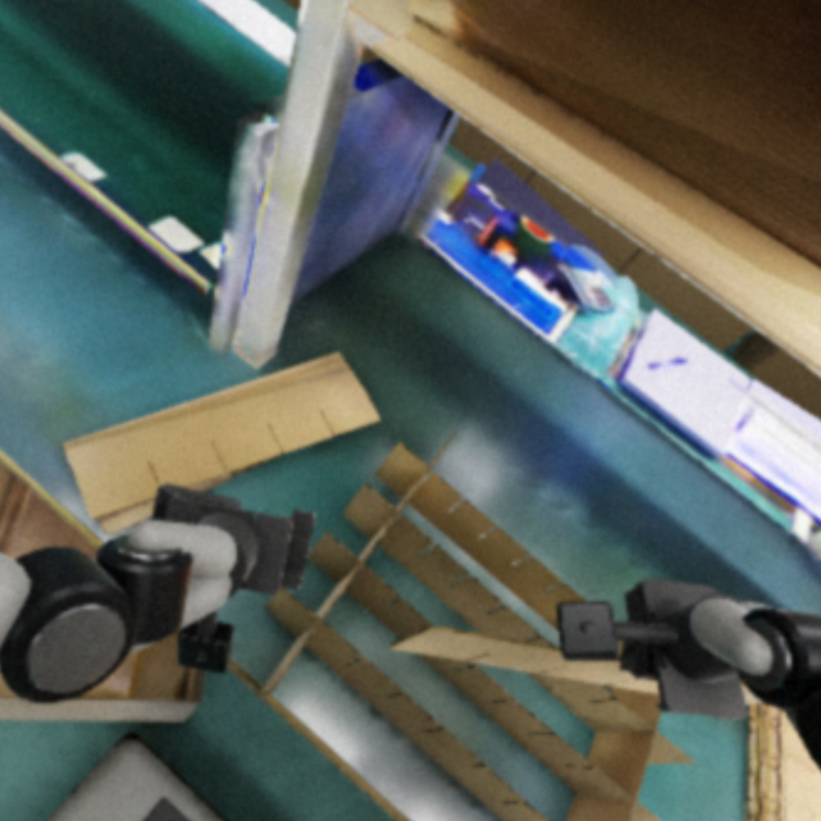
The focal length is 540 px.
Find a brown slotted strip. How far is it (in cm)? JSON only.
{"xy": [126, 472], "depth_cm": 68.2}
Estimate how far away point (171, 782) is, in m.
1.09
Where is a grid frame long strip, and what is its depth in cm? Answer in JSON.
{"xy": [541, 740], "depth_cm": 64.8}
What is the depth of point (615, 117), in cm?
40.1
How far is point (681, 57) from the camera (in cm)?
36.3
